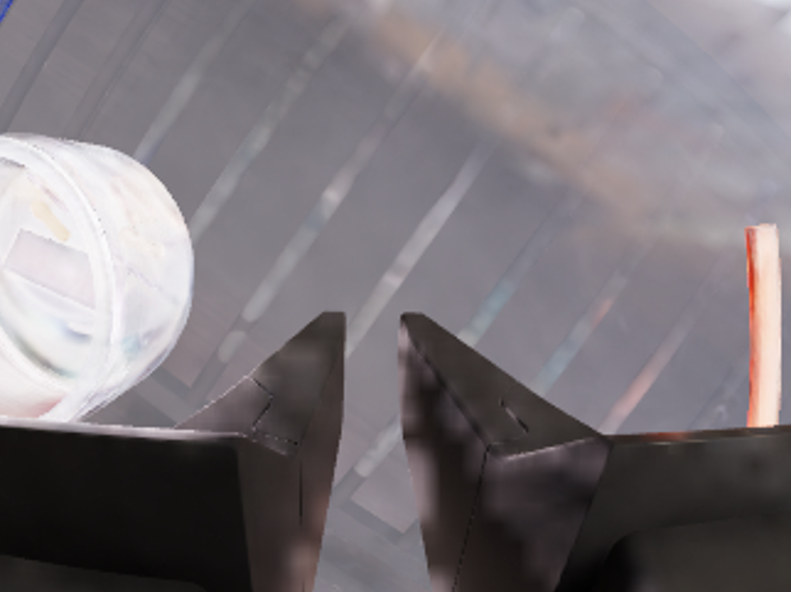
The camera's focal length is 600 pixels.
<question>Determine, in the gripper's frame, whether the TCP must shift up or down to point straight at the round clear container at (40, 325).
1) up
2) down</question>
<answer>2</answer>
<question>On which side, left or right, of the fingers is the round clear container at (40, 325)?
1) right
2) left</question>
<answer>2</answer>
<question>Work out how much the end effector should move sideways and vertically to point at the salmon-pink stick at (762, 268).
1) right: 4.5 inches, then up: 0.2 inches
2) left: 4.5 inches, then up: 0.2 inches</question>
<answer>1</answer>
